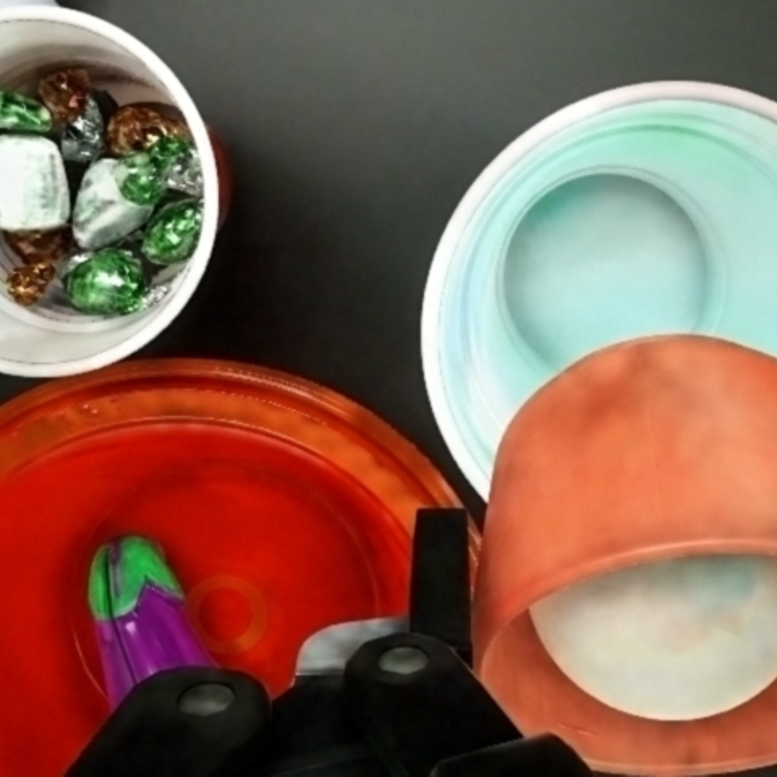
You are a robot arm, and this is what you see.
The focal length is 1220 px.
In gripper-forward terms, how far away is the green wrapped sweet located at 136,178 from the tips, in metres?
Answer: 0.131 metres
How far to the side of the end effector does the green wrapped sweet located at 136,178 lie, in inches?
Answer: 4.1 inches to the left
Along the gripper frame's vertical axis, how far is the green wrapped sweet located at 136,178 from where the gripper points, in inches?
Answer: 1.3 inches up
